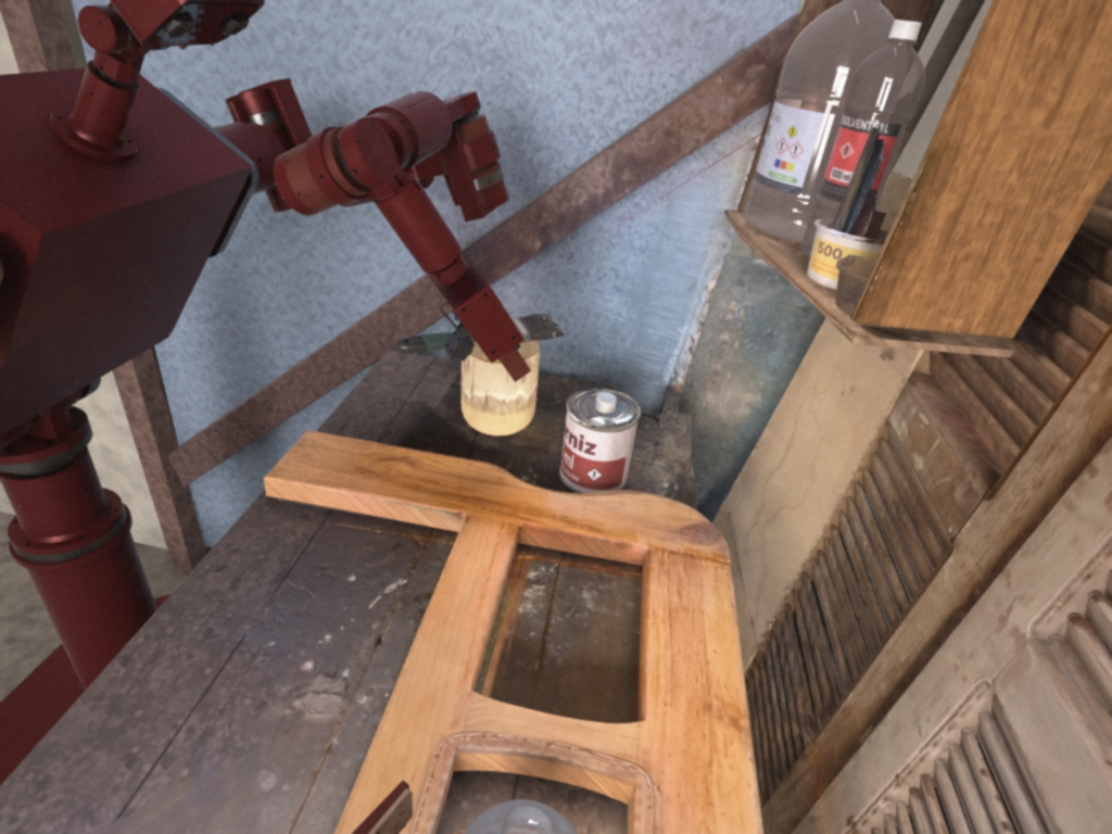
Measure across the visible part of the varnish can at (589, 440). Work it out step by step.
Actual size ≈ 10.3 cm
Opposite edges: (563, 438), (632, 445)
Size in pixels = √((632 - 563)² + (445 - 438)²) = 69 px
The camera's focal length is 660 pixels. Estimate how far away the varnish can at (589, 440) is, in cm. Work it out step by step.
Distance = focal length · actual size / size in pixels = 660 · 10.3 / 69 = 98.5 cm
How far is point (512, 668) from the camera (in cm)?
72.5
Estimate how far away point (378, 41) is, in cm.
108.8
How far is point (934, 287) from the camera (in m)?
0.65
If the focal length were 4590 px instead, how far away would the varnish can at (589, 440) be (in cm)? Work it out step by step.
Distance = focal length · actual size / size in pixels = 4590 · 10.3 / 69 = 685.2 cm
